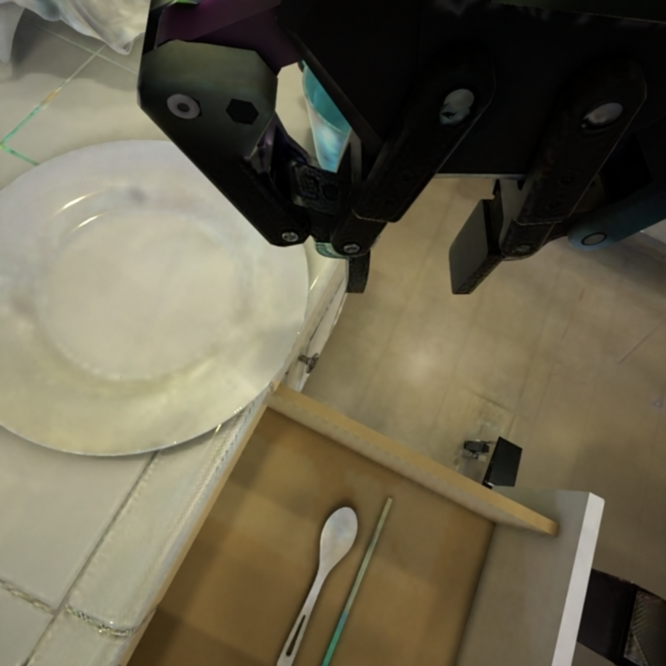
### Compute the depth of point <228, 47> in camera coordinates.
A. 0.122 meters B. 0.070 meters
B

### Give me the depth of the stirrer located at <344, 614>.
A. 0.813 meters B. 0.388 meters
B

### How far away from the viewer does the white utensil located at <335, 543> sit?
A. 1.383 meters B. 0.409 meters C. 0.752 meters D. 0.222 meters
B

